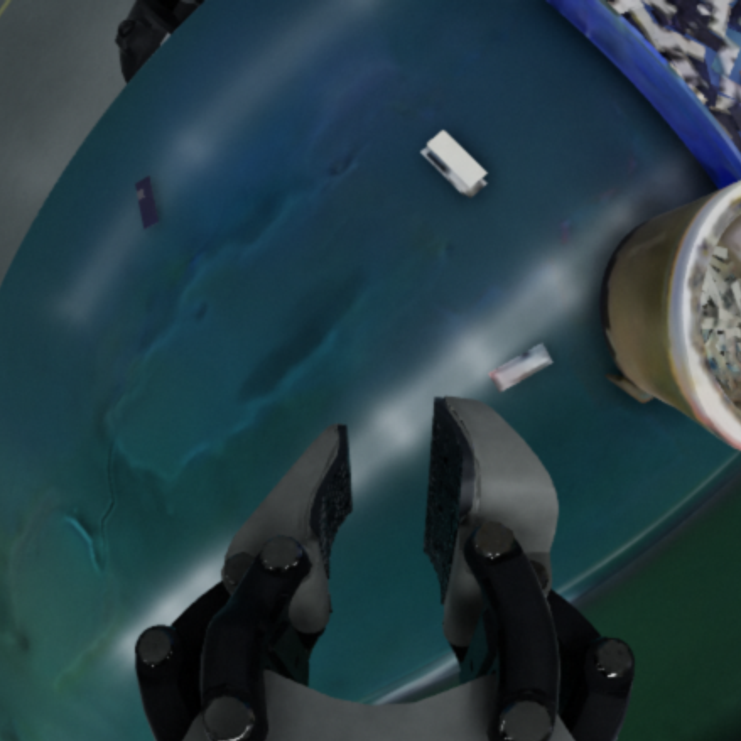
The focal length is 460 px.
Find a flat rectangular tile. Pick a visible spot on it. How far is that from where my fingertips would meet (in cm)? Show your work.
Where the fingertips would meet: pixel (390, 431), depth: about 13.3 cm
Flat rectangular tile: pixel (525, 363), depth: about 24.0 cm
Forward = object depth - fingertip depth = 24.0 - 13.3 = 10.7 cm
Right of the fingertips: about 6.9 cm
Down from the fingertips: about -2.9 cm
Straight-line distance = sqrt(forward^2 + right^2 + down^2) = sqrt(10.7^2 + 6.9^2 + (-2.9)^2) = 13.1 cm
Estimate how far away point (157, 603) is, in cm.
31.9
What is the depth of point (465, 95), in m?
0.21
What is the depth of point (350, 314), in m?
0.25
